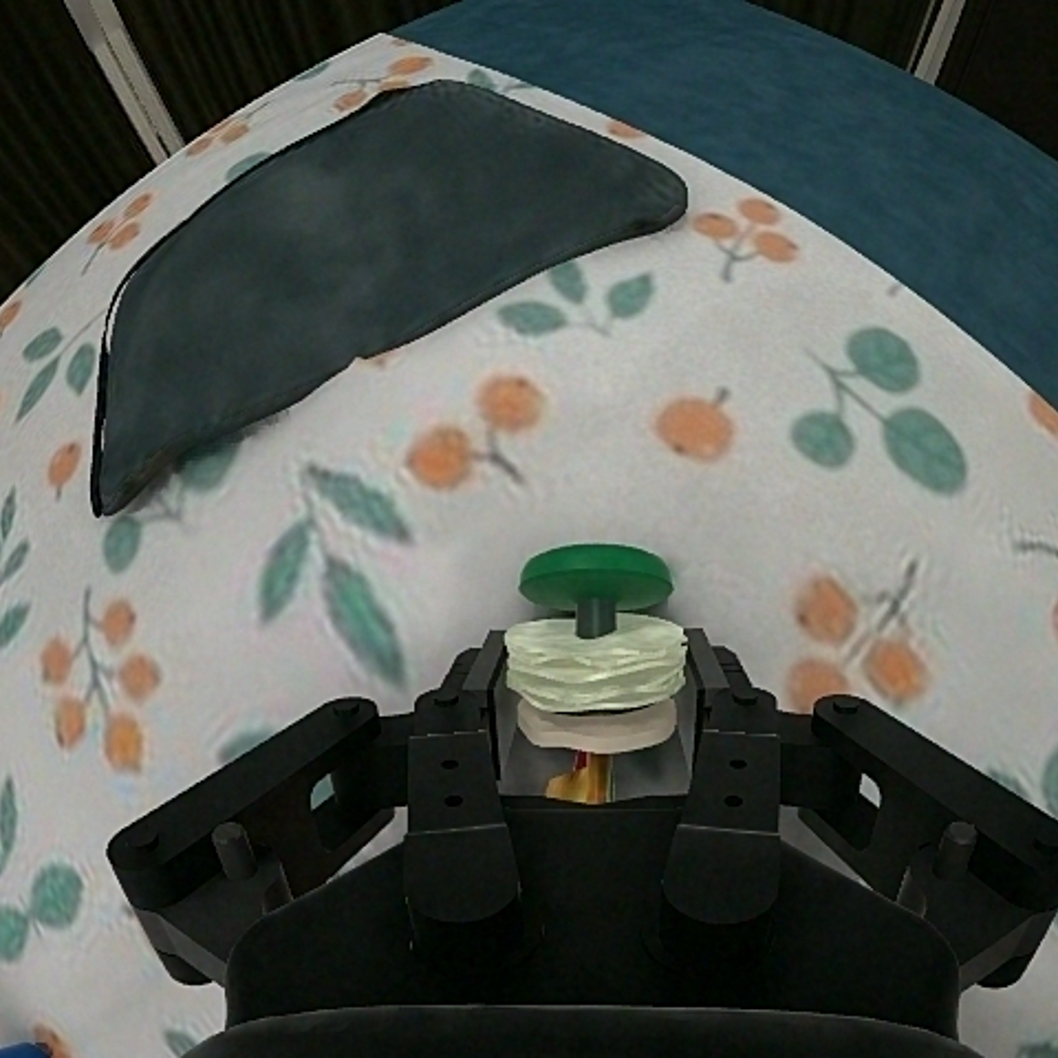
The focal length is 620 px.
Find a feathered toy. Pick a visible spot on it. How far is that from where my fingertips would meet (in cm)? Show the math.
Where the fingertips would meet: at (596, 673), depth ~ 15.2 cm
Feathered toy: at (589, 666), depth ~ 12.7 cm
Ahead = object depth - fingertip depth = 12.7 - 15.2 = -2.5 cm
Right of the fingertips ~ -0.2 cm
Down from the fingertips ~ -0.7 cm
Total distance = sqrt(ahead**2 + right**2 + down**2) = sqrt((-2.5)**2 + (-0.2)**2 + (-0.7)**2) = 2.6 cm
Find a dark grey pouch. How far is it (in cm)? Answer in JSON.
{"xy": [344, 250], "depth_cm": 21.6}
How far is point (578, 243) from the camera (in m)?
0.216
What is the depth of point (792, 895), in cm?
6.1
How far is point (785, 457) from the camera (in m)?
0.186
